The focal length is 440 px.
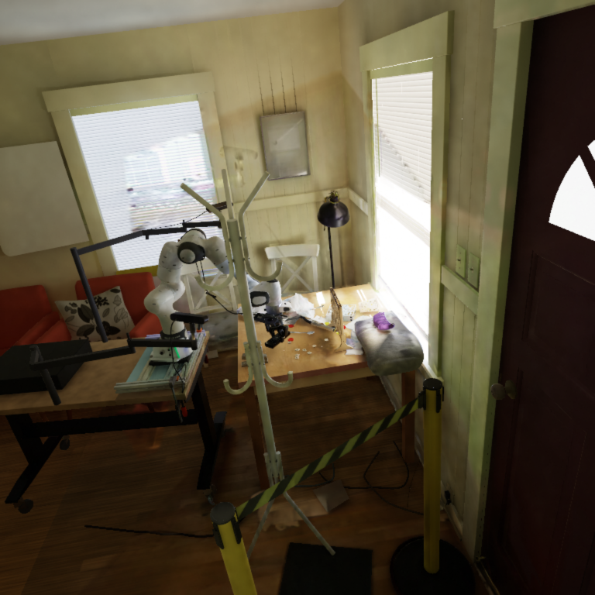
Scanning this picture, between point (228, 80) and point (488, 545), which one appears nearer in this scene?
point (488, 545)

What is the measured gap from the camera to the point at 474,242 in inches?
60.28

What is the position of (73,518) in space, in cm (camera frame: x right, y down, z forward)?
(-123.3, 121.6, 242.8)

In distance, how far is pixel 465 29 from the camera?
137.9 cm

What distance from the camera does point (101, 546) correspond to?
7.386 feet

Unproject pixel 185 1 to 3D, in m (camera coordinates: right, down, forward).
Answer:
(-0.565, -1.491, 2.227)

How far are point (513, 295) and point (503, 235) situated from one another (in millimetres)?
194

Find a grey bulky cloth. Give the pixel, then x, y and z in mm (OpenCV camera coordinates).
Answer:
(392, 350), at (452, 253, 2104)

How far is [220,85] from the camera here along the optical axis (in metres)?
3.030

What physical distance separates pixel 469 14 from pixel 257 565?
234.7 centimetres

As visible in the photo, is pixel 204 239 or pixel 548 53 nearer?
pixel 548 53

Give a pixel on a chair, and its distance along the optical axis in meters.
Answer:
(308,252), 3.394 meters

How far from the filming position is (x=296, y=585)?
1.961 meters

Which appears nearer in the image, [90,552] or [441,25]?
[441,25]

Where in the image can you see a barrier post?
(243, 581)

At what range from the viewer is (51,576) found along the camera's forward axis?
6.998 ft

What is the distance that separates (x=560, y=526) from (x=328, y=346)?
4.149ft

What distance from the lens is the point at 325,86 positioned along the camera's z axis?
3110 mm

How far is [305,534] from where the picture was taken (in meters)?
2.185

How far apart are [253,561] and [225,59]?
9.825 ft

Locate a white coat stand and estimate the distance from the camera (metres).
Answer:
(269,455), 1.972 metres
